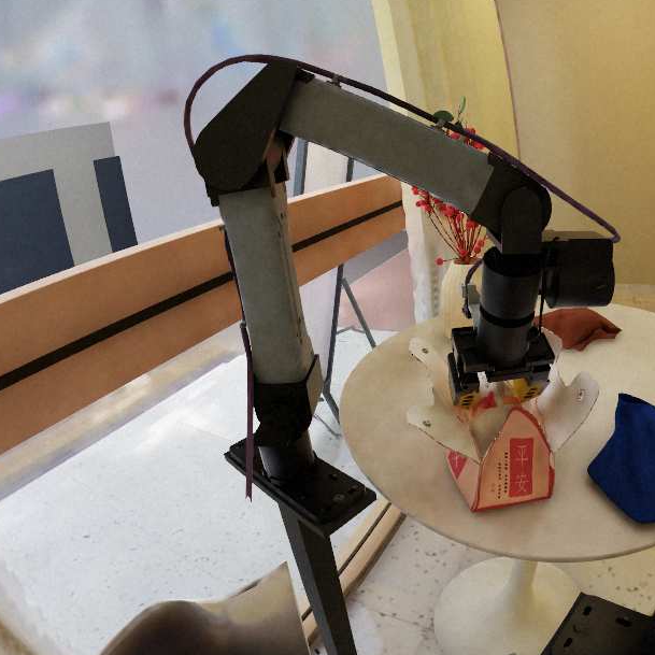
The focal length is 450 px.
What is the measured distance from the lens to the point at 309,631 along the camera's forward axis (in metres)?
0.956

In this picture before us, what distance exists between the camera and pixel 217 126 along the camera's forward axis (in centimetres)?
34.1

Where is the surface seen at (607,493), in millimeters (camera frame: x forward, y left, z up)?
(400, -303, -187)

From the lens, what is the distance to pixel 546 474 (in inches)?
16.78

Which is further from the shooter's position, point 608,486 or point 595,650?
point 608,486

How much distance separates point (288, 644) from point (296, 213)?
0.691 meters

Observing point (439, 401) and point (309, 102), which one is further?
point (439, 401)

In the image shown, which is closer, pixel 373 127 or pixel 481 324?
pixel 373 127

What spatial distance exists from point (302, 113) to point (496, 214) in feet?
0.596

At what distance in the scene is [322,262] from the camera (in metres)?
0.851

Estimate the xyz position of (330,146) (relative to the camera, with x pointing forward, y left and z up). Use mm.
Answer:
(356, -3, 152)

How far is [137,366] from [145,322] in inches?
2.27

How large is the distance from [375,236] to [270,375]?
0.656 metres

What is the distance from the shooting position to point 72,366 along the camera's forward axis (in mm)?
454

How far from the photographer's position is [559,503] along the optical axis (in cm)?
42.0

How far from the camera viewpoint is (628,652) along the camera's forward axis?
22.5 centimetres

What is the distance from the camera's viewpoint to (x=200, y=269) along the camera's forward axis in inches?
23.78

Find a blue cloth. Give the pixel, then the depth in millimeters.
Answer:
[643,447], 412 millimeters
